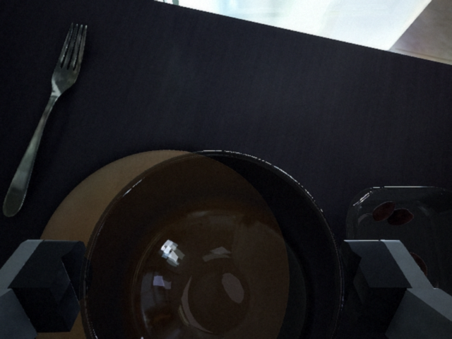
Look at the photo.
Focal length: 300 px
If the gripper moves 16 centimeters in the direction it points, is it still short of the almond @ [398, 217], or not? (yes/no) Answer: no
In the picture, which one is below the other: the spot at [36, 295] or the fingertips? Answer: the spot at [36, 295]
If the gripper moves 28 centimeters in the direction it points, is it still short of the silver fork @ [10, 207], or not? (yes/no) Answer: no
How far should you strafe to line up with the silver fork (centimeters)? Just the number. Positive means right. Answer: -16.1
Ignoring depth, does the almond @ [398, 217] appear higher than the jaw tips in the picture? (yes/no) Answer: yes
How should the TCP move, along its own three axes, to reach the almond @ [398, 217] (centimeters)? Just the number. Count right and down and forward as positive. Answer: +13.3, +8.1, +11.1
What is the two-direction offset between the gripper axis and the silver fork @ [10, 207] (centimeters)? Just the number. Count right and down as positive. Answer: -16.1, +7.7
